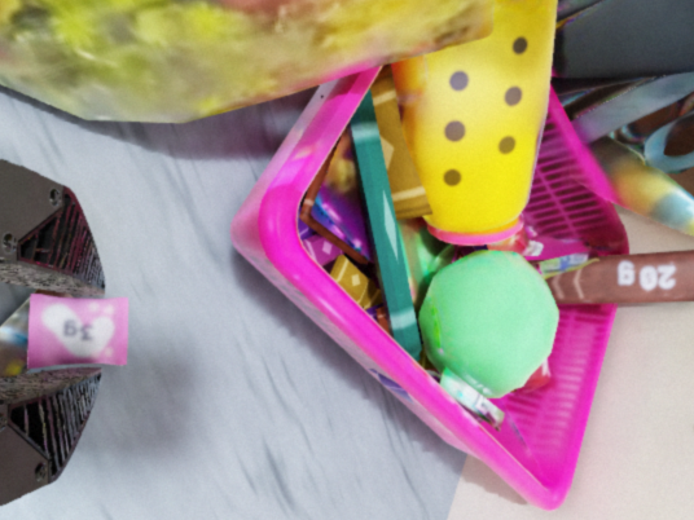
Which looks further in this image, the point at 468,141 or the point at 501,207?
the point at 501,207

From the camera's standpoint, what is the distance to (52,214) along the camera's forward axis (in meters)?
0.140

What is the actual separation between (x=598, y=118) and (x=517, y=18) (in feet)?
0.481

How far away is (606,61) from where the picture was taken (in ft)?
1.069

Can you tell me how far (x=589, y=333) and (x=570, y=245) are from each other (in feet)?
0.267

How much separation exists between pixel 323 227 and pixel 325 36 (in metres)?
0.130

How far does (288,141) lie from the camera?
0.308 metres

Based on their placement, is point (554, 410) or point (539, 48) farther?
point (554, 410)

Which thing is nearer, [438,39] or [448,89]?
[438,39]

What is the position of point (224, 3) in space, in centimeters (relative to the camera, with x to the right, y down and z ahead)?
(-3.8, -7.8, 16.3)

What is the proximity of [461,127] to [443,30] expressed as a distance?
0.299ft

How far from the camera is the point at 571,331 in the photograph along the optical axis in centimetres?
42.9

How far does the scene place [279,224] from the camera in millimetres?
208

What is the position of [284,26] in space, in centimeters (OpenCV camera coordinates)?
(-2.1, -7.5, 17.5)

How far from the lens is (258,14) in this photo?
167mm

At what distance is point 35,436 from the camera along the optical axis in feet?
0.433

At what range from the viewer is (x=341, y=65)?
0.214 m
